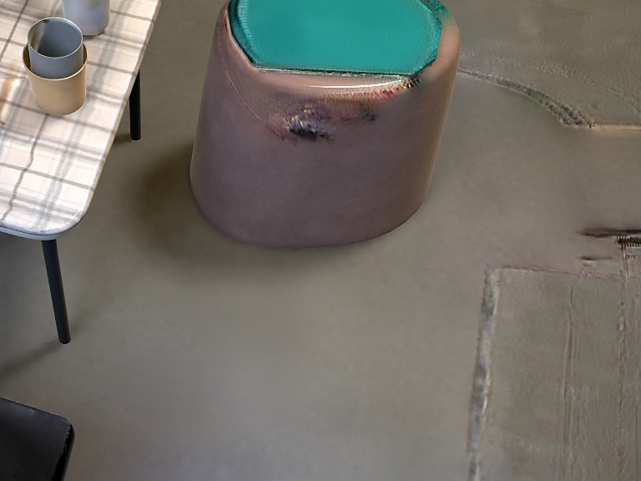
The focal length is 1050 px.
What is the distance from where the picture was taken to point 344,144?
1771mm

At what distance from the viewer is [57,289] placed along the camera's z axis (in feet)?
5.53

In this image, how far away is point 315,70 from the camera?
5.473ft

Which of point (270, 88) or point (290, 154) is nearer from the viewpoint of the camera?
point (270, 88)

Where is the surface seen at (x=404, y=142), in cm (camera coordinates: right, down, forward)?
(14.5, -16.9, 181.9)

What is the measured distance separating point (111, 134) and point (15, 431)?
43.6 cm

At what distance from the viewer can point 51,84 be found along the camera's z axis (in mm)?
1437

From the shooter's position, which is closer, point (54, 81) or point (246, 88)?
point (54, 81)

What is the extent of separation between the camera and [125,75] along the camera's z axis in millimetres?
1557

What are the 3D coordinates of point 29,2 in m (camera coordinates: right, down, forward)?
(-0.443, -0.361, 1.603)

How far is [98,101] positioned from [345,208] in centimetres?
56.7

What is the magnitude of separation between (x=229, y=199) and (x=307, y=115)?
0.980ft

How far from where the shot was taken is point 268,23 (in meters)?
1.70

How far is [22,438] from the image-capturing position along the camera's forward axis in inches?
52.24

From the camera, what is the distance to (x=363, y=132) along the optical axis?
1.75 m

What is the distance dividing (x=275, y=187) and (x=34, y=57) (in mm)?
563

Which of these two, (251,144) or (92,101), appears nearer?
(92,101)

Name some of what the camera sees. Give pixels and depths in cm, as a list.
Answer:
- tan cup (63,93): 145.8 cm
- stool (262,156): 179.4 cm
